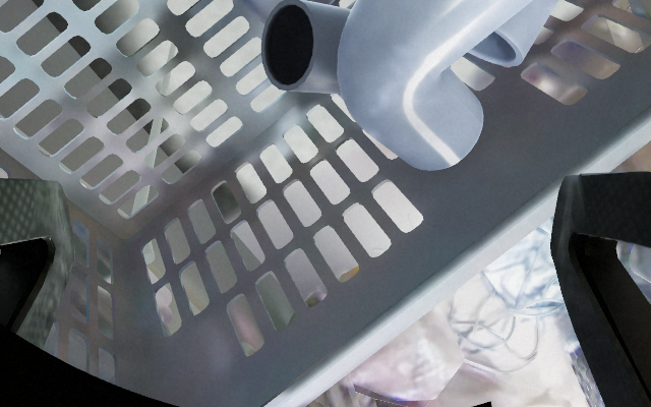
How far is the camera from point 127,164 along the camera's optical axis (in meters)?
0.34

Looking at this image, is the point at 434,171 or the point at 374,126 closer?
the point at 374,126

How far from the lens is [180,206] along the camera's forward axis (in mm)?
365

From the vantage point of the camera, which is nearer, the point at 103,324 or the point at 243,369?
the point at 243,369

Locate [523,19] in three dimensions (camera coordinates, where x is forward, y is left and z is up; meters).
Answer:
(0.244, -0.085, 0.079)

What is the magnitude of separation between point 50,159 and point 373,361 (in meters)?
0.87

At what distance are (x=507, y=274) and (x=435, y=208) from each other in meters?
1.03

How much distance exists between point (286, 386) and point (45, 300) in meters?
0.18

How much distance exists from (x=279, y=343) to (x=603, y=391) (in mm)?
201

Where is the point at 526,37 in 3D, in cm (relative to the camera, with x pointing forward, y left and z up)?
(24.9, -8.8, 7.3)

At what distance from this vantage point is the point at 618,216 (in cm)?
7.3

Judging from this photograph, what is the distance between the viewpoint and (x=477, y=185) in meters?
0.26

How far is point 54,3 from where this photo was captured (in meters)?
0.28

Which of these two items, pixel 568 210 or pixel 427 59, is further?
pixel 427 59

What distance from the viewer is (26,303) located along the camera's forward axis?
0.08 metres

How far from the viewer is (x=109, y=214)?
35.8 cm

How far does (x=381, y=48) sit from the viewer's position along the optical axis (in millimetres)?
218
